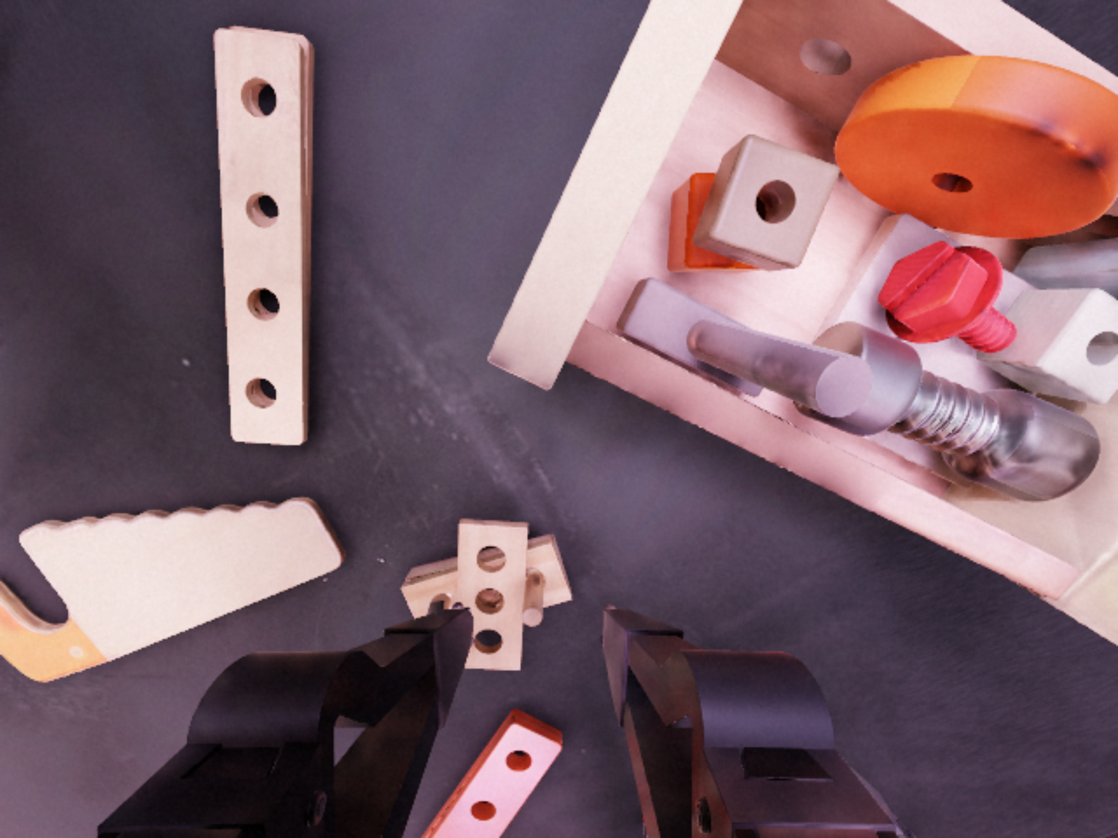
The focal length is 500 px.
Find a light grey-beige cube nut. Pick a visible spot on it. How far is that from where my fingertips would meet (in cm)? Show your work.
Where the fingertips would meet: pixel (537, 628), depth: about 15.0 cm
Light grey-beige cube nut: pixel (781, 236), depth: about 14.2 cm
Ahead = object depth - fingertip depth = 14.2 - 15.0 = -0.8 cm
Right of the fingertips: about 7.0 cm
Down from the fingertips: about -11.5 cm
Total distance = sqrt(ahead^2 + right^2 + down^2) = sqrt((-0.8)^2 + 7.0^2 + (-11.5)^2) = 13.5 cm
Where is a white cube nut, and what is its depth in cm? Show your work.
Location: (1057, 323)
Edge pixels: (1047, 289), (1047, 394)
Apparent size = 394 - 289 = 105 px
Real size: about 3.7 cm
Distance from the camera = focal length * real size / apparent size = 500 * 3.7 / 105 = 17.6 cm
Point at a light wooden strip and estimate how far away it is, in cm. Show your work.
Location: (271, 161)
Edge pixels: (260, 33), (262, 443)
Apparent size = sqrt((262 - 260)^2 + (443 - 33)^2) = 410 px
Real size: about 14.8 cm
Distance from the camera = focal length * real size / apparent size = 500 * 14.8 / 410 = 18.0 cm
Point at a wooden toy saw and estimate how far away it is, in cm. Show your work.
Location: (126, 604)
Edge pixels: (141, 513), (182, 631)
Apparent size = sqrt((182 - 141)^2 + (631 - 513)^2) = 125 px
Real size: about 5.9 cm
Distance from the camera = focal length * real size / apparent size = 500 * 5.9 / 125 = 23.6 cm
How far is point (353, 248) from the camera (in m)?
0.199
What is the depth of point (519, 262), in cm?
20.1
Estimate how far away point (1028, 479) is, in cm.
16.7
